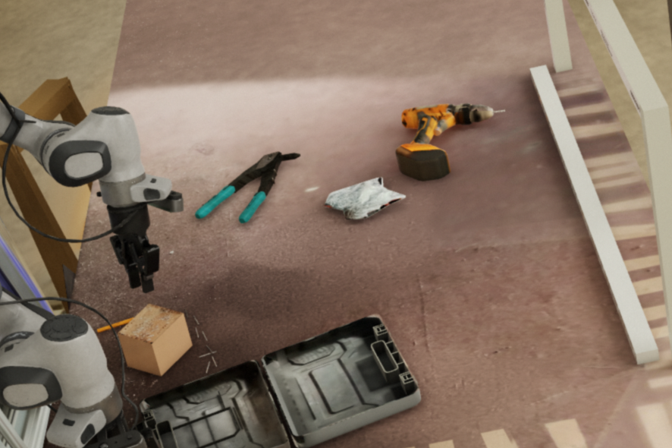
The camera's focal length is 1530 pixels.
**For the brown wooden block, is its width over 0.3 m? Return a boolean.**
False

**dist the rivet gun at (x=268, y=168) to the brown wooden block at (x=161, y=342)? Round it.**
~0.7 m

